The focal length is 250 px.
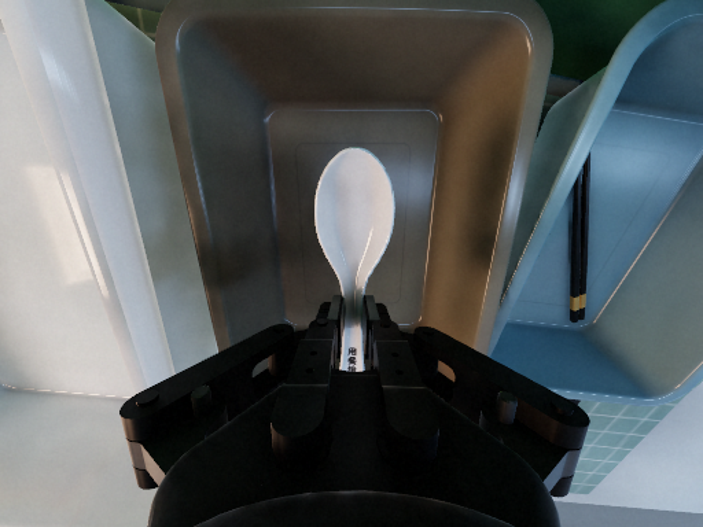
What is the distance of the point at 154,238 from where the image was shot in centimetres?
18.4

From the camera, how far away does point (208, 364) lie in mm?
85

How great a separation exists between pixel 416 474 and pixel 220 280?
0.181m

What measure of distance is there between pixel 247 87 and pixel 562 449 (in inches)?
10.38

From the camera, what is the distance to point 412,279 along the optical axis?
0.282 metres

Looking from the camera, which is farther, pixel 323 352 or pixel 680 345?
pixel 680 345

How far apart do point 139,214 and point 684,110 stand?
0.451m

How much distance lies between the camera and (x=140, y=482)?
69 mm

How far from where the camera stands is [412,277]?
11.06 inches

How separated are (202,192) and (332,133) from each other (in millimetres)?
128

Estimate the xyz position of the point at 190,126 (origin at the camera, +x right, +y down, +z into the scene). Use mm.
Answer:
(-100, -85, 155)

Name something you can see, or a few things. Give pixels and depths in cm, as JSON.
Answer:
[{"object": "black chopsticks", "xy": [586, 198], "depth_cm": 25.1}, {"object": "white spoon", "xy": [360, 203], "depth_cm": 13.2}]

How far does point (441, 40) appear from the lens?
0.153m

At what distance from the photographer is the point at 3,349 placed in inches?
13.48

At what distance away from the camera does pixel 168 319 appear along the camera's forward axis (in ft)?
0.685

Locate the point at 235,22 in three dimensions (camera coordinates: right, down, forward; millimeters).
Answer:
(-66, -137, 141)

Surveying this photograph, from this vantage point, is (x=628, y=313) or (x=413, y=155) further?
(x=628, y=313)

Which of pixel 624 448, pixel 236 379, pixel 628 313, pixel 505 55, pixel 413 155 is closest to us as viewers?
pixel 236 379
